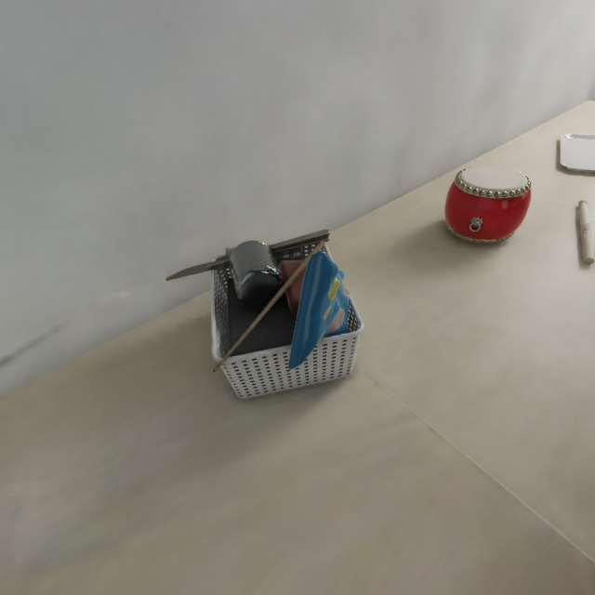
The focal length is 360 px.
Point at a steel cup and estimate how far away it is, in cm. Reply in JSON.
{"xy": [249, 280], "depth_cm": 43.9}
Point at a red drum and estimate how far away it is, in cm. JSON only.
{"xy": [488, 212], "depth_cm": 61.3}
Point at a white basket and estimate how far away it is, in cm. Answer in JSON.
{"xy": [275, 389], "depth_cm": 45.4}
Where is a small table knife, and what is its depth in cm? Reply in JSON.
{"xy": [305, 237], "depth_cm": 53.5}
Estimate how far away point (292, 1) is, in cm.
47.8
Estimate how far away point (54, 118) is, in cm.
38.4
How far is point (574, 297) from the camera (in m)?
0.543
